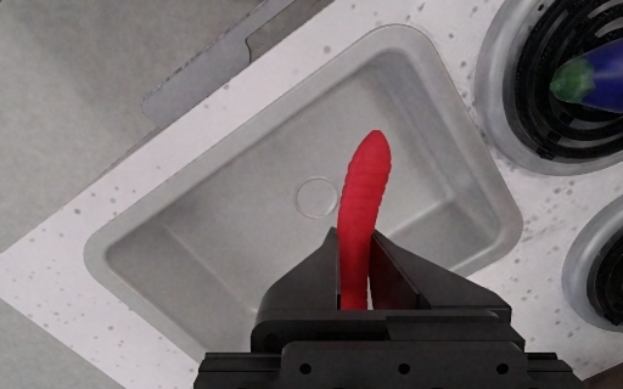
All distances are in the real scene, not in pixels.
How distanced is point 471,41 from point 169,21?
692 millimetres

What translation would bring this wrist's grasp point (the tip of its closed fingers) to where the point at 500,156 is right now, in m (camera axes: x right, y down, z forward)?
(0.103, -0.045, 0.074)

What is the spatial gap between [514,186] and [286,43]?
0.575ft

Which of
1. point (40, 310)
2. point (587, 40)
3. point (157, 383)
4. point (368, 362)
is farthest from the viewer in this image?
point (157, 383)

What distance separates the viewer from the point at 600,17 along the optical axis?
0.196 metres

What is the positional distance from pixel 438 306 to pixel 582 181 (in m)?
0.225

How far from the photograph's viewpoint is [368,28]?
8.23 inches

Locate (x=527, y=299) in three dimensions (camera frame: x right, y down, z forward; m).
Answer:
(0.170, 0.083, 0.299)

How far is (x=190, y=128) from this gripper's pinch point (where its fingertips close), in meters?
0.122

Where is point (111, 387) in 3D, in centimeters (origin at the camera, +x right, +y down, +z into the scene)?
(-61.0, 58.8, 116.0)

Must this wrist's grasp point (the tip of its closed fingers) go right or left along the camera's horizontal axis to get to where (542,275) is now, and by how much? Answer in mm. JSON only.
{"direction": "right", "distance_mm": 157}

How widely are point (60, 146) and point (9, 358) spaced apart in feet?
2.297

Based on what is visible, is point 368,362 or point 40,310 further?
point 40,310

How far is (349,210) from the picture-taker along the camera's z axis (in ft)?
0.504

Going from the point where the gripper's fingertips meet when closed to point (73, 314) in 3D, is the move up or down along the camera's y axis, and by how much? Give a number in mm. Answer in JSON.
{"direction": "down", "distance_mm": 68}

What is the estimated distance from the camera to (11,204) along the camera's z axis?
2.918 feet

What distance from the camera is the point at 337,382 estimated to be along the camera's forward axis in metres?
0.078

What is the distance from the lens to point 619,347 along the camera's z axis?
32.8 centimetres

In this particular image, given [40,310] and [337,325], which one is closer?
[337,325]

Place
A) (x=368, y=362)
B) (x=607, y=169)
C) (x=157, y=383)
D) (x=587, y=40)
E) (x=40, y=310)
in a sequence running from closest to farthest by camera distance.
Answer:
(x=368, y=362)
(x=587, y=40)
(x=607, y=169)
(x=40, y=310)
(x=157, y=383)

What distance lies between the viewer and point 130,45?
0.758m

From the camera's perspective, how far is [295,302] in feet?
0.317

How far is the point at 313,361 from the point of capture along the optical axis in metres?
0.077

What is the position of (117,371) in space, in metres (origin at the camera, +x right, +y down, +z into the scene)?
(-0.157, 0.143, 0.308)

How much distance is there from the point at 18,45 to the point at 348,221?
89.0 cm

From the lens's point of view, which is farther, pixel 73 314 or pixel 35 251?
pixel 73 314

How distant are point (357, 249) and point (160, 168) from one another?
144 millimetres
